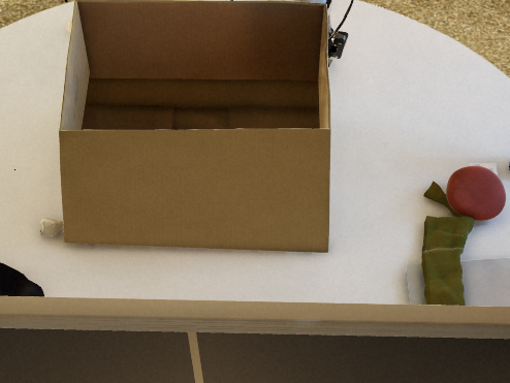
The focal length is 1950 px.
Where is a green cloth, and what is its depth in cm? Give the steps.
Pixel: (448, 230)
Opposite edges: (423, 242), (465, 244)
Apparent span = √((465 − 423)² + (244 − 242)²) = 42 px
Physical span ≈ 7.3 cm
Depth = focal length × physical span / apparent span = 1950 × 7.3 / 42 = 338.9 cm
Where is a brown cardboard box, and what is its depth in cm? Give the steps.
Pixel: (232, 81)
Opposite edges: (59, 122), (331, 127)
Apparent span = √((331 − 59)² + (127 − 122)²) = 272 px
Physical span ≈ 48.6 cm
Depth = focal length × physical span / apparent span = 1950 × 48.6 / 272 = 348.4 cm
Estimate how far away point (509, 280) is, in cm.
335.5
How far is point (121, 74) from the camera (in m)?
3.658
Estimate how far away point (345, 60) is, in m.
3.822
